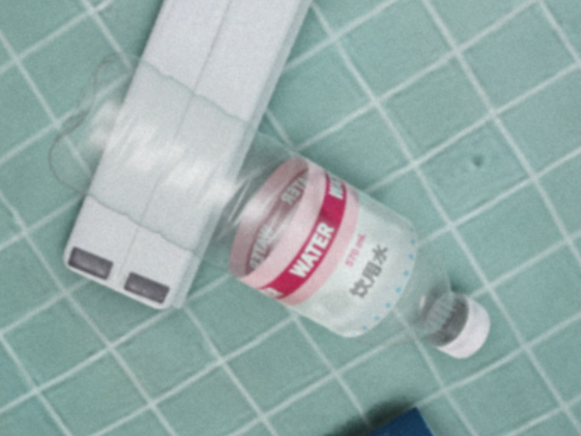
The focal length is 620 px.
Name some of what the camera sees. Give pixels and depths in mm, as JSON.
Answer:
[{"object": "clear plastic bottle", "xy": [186, 164], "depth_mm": 240}]

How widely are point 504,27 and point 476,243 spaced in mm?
111

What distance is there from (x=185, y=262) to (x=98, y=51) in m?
0.120

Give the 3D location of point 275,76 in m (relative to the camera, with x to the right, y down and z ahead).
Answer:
(-0.008, -0.072, 0.311)

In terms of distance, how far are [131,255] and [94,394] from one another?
8.9 centimetres

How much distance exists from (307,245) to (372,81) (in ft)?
0.353

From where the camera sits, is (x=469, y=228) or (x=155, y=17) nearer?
(x=155, y=17)

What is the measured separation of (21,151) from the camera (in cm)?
31.4

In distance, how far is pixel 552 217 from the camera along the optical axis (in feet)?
1.122

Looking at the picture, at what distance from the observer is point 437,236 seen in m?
0.339

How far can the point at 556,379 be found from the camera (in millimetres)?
358

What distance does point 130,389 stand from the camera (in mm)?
342

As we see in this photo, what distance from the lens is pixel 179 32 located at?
0.295 m

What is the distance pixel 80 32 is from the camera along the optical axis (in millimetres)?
306

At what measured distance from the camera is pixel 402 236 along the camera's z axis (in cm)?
28.4

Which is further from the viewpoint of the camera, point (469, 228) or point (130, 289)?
point (469, 228)

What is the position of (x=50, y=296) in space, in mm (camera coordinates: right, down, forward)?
(-133, 44, 329)
